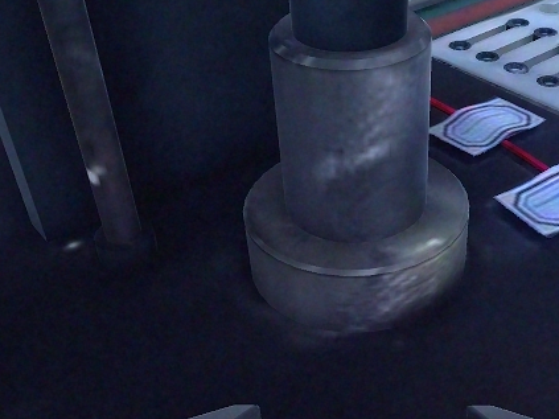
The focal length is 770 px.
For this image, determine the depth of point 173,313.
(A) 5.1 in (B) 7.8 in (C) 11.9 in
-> (B)
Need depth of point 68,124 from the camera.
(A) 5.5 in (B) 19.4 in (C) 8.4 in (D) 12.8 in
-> (C)
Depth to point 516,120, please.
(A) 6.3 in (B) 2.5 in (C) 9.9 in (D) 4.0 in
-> (C)
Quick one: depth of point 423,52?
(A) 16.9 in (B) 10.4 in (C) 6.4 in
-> (C)
